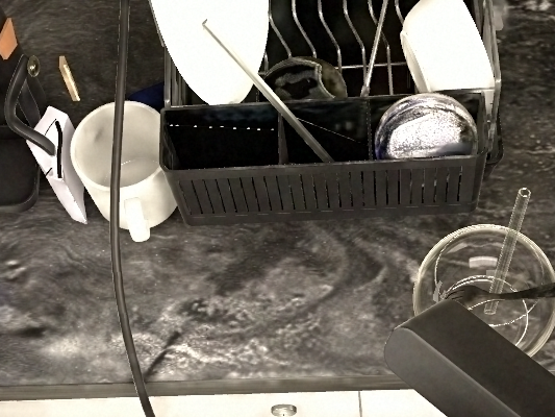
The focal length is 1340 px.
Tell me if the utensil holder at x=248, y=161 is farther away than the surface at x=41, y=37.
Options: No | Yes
No

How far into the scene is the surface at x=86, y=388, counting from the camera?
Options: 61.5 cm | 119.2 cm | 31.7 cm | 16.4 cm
119.2 cm

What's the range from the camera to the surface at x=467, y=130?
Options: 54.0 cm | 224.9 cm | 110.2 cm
110.2 cm

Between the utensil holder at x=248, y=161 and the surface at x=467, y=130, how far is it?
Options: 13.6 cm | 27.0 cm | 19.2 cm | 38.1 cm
19.2 cm

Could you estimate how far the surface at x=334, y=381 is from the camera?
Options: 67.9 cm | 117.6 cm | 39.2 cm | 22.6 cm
117.6 cm

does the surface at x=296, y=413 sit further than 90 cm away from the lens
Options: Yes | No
Yes

